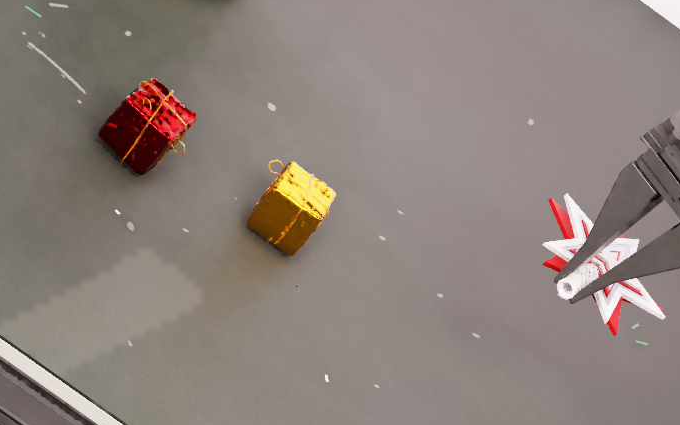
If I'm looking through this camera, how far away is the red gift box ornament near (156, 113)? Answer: about 146 centimeters
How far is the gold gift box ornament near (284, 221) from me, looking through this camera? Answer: about 149 centimeters
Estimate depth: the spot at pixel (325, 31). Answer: about 168 centimeters
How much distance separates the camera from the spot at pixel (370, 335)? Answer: about 149 centimeters
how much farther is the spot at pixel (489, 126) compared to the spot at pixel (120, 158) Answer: about 22 centimeters
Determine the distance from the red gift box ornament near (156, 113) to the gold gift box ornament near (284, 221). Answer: about 9 centimeters
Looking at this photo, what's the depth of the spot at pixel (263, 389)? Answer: about 141 centimeters
